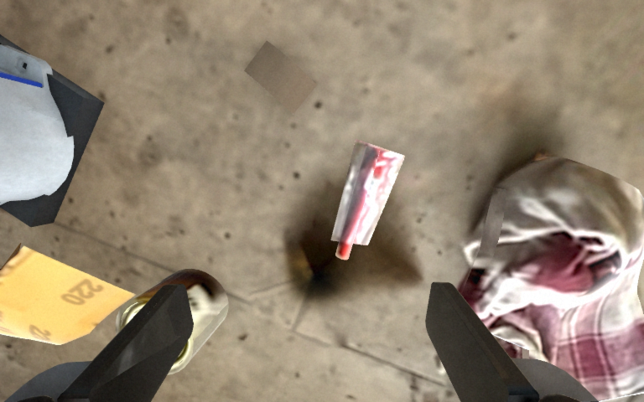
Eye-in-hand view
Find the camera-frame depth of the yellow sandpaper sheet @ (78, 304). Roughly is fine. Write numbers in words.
Twenty-eight centimetres.
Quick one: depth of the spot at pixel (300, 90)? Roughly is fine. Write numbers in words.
Twenty-five centimetres.
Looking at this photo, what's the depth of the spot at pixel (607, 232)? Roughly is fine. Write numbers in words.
Twenty centimetres.
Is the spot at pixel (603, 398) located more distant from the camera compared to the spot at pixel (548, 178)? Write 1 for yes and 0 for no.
1
